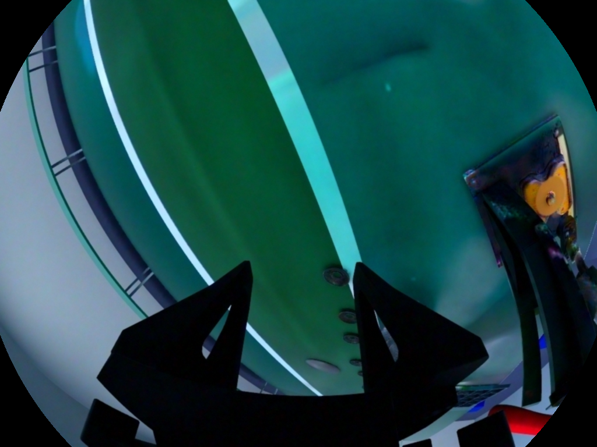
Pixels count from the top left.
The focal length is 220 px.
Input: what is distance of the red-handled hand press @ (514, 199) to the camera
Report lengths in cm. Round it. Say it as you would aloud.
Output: twelve centimetres
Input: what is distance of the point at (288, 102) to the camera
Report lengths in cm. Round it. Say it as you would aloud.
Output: twenty centimetres
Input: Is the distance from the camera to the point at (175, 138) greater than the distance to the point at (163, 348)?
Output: yes
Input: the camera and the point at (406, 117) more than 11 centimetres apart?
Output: yes
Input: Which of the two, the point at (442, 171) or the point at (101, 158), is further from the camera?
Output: the point at (101, 158)
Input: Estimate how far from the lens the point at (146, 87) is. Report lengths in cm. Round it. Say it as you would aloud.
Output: twenty-five centimetres
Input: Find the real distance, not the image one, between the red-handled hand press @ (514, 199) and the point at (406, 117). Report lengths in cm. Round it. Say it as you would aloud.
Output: twelve centimetres
